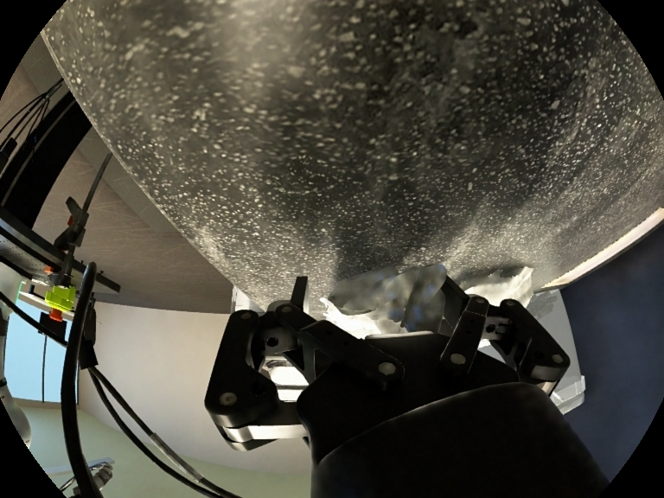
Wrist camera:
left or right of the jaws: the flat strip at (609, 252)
right
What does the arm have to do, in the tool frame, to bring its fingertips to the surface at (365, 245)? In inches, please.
0.1 to the left, 0.9 up and 0.4 forward
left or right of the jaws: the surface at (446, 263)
right
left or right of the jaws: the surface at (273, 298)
left
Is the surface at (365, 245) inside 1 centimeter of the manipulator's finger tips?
No
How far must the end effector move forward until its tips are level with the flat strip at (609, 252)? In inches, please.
1.1
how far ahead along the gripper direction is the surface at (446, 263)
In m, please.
0.035
